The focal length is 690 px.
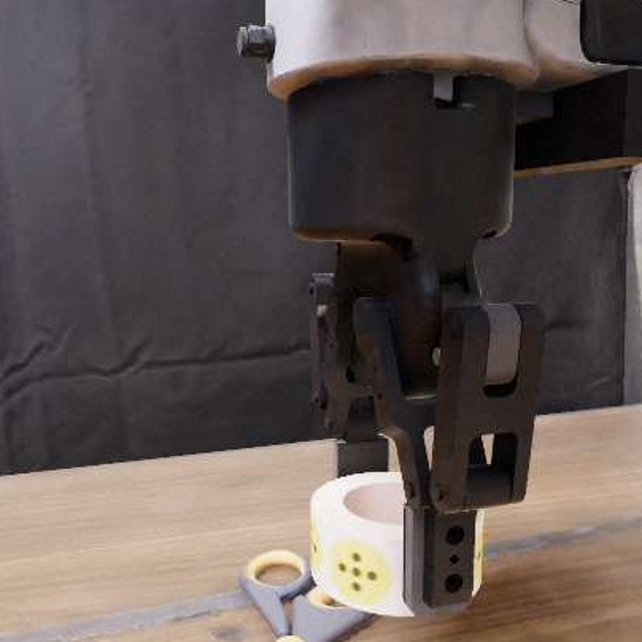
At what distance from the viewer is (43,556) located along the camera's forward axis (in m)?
0.443

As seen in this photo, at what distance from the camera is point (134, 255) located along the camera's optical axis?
717mm

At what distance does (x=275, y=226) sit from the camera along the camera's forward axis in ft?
2.547

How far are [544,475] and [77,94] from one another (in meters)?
0.573

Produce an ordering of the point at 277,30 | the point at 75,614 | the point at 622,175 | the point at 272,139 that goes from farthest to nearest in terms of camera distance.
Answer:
the point at 622,175, the point at 272,139, the point at 75,614, the point at 277,30

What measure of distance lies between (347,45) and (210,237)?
1.872ft

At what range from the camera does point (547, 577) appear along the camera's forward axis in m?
0.418

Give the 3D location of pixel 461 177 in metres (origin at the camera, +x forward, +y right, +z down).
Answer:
(0.206, 0.041, -0.042)

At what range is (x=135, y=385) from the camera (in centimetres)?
72.0

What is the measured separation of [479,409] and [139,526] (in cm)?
37.0

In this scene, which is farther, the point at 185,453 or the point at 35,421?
the point at 185,453

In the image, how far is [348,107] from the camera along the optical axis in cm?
20.5

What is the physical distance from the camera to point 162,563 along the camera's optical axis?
0.434 metres

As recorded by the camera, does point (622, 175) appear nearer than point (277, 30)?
No

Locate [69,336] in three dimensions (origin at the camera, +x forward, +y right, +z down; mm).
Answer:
(697, -256, 15)

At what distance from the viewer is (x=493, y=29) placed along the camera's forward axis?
19.7 centimetres

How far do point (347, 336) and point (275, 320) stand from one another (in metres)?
0.518

